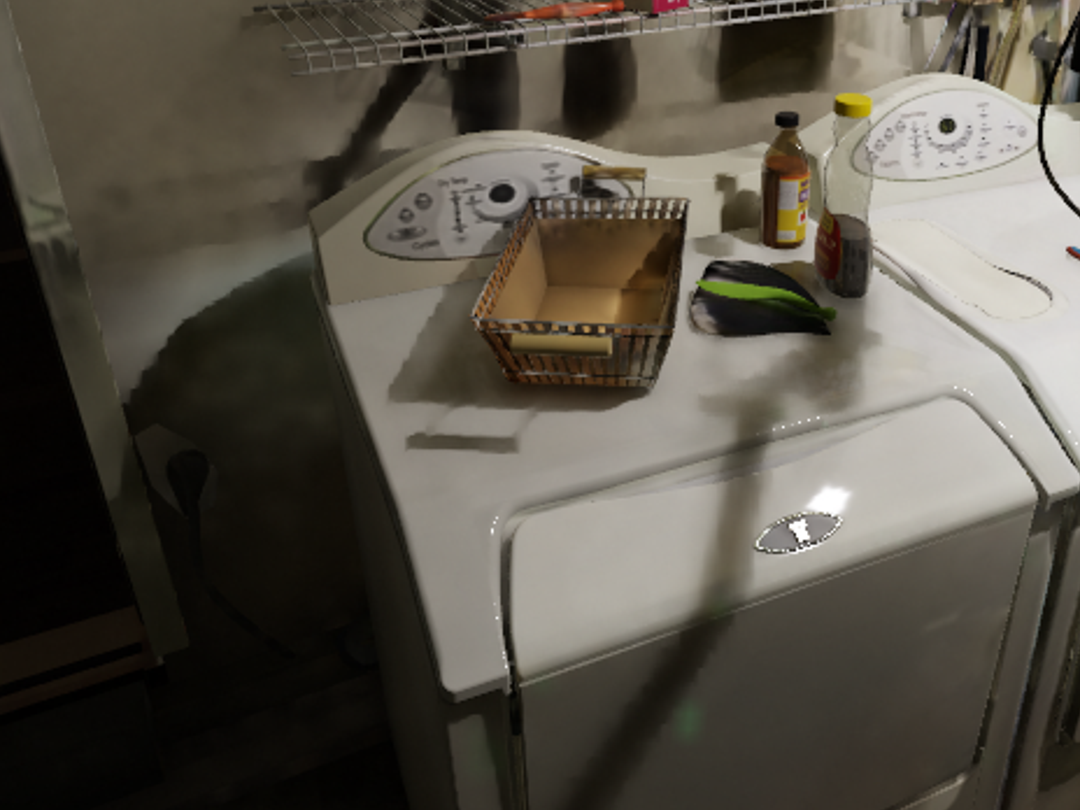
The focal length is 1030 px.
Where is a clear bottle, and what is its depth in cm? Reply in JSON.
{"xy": [846, 196], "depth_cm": 121.5}
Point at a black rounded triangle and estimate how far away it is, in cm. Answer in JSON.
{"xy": [727, 317], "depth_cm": 120.7}
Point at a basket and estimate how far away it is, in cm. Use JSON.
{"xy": [601, 282], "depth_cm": 128.3}
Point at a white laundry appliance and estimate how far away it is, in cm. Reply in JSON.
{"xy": [752, 683], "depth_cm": 98.6}
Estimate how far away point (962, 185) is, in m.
1.588
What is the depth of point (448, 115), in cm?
155.6
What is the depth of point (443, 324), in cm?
120.3
